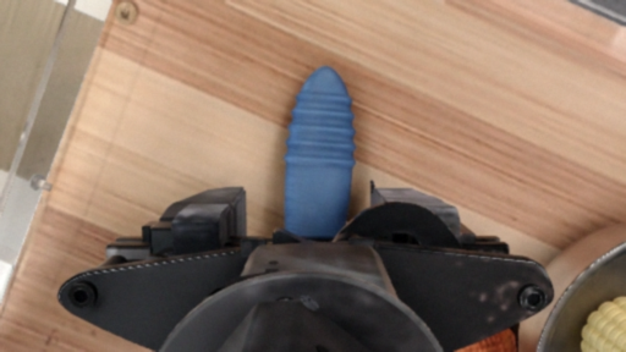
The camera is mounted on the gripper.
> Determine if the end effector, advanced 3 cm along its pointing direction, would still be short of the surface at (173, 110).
No
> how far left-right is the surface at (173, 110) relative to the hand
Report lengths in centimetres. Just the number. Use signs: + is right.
-4.7
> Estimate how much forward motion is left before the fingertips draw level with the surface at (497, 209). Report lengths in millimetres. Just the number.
13
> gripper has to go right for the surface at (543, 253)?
Yes
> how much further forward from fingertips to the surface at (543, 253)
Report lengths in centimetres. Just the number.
1.3
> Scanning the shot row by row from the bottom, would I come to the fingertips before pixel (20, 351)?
No
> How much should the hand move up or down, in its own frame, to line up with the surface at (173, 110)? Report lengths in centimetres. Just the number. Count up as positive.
3.5
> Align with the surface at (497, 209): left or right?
right
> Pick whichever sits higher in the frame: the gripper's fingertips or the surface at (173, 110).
The surface at (173, 110)
